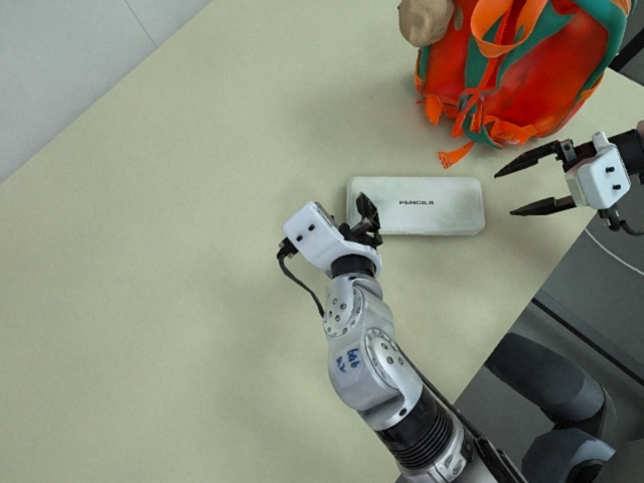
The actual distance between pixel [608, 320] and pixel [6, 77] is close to 1701 mm.
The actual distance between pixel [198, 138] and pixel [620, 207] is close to 1508 mm.
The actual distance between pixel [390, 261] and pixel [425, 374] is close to 166 mm.
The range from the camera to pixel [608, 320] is 1133 mm.
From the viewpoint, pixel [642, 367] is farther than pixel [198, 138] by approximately 403 mm.
